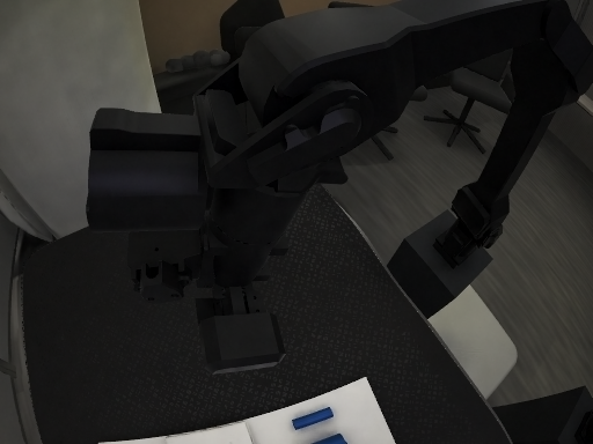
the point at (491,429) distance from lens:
28.9 cm.
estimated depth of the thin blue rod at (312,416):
29.6 cm.
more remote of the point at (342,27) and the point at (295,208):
The point at (295,208).
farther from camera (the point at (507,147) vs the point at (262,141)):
The point at (507,147).
